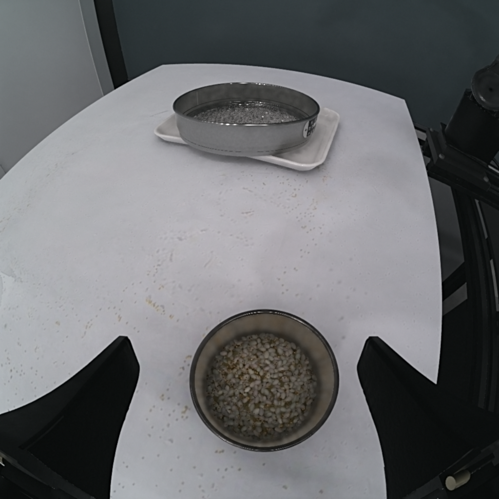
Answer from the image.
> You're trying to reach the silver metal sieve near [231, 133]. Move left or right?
Relative to my fingers, the silver metal sieve near [231, 133] is on my left.
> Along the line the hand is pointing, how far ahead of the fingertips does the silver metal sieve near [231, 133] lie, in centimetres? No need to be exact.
Along the gripper's pointing direction, the silver metal sieve near [231, 133] lies ahead of the fingertips by 21 cm.
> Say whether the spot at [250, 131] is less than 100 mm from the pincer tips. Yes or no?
no
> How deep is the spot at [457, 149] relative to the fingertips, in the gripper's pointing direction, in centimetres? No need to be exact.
The fingertips would draw level with the spot at [457, 149] after a forward move of 25 cm.
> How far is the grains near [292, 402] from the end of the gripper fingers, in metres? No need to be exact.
The Euclidean distance from the gripper fingertips to the grains near [292, 402] is 0.06 m.
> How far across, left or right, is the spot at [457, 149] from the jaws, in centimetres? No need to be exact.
Measured left/right from the fingertips, the spot at [457, 149] sits 33 cm right.
